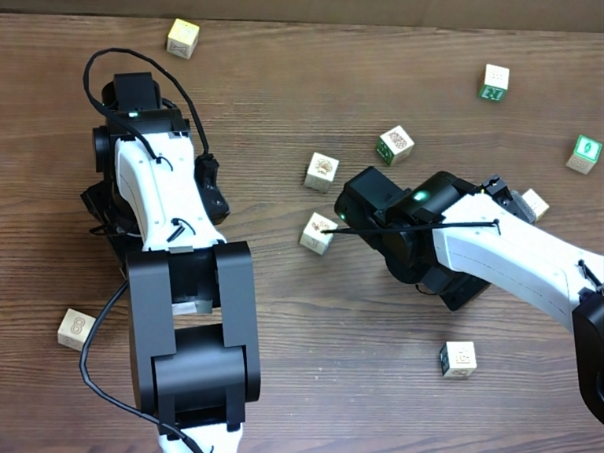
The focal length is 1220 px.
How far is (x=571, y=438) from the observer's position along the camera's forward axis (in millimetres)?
1338

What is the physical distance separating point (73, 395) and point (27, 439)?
64 millimetres

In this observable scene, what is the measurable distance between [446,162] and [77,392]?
1.703 ft

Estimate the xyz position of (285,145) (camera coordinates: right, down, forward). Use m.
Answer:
(-0.020, -0.095, 1.447)

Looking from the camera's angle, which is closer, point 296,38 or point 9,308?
point 9,308

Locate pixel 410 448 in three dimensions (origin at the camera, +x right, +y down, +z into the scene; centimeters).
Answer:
(11.6, 23.6, 130.2)

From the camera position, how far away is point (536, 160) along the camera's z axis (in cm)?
149.7

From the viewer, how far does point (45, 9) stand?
151.5cm

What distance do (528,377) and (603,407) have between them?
33.3cm

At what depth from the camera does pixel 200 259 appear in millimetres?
906

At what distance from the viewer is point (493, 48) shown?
156.5 centimetres

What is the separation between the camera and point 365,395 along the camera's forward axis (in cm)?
132.1

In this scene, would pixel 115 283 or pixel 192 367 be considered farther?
pixel 115 283

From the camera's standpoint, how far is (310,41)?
1522 mm

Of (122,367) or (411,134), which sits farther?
(411,134)

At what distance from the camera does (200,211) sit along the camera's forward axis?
0.950m

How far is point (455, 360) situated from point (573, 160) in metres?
0.321

